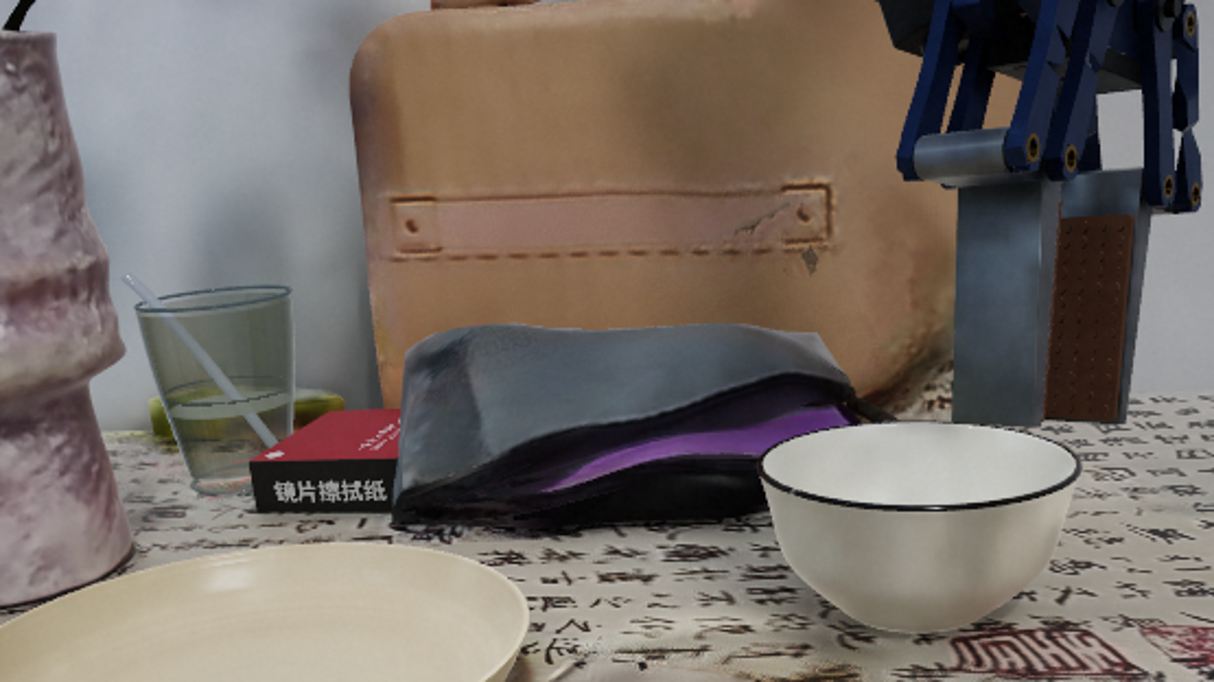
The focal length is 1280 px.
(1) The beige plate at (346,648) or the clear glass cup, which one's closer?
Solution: The beige plate.
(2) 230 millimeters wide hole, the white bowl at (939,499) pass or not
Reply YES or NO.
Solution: YES.
